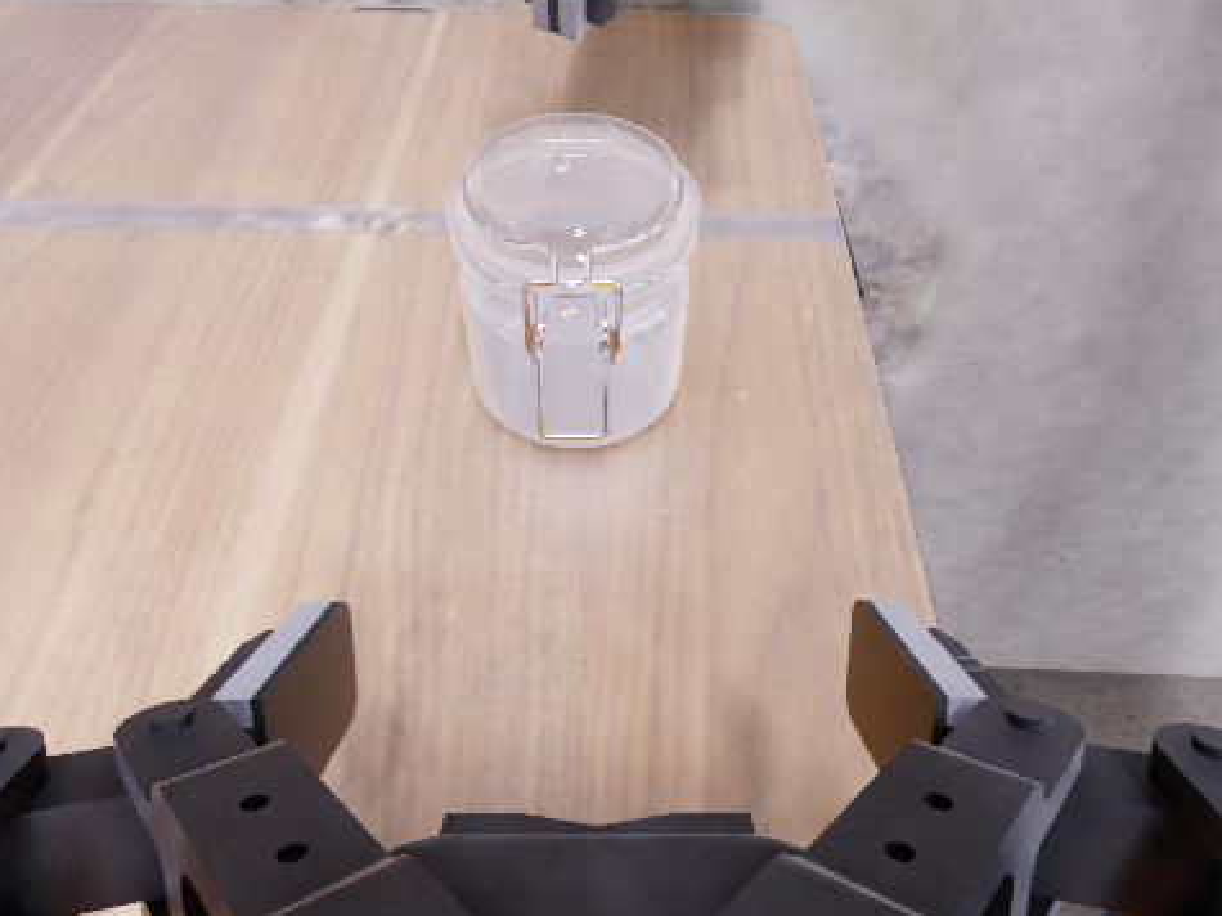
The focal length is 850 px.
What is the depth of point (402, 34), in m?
0.510
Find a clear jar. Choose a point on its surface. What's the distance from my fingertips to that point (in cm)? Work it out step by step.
Where the fingertips would meet: pixel (601, 640), depth ~ 15.2 cm
Clear jar: pixel (559, 219), depth ~ 24.5 cm
Ahead = object depth - fingertip depth = 24.5 - 15.2 = 9.3 cm
Right of the fingertips ~ -1.3 cm
Down from the fingertips ~ -10.4 cm
Straight-line distance = sqrt(ahead**2 + right**2 + down**2) = sqrt(9.3**2 + (-1.3)**2 + (-10.4)**2) = 14.0 cm
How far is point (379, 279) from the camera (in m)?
0.367
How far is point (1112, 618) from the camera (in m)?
1.089
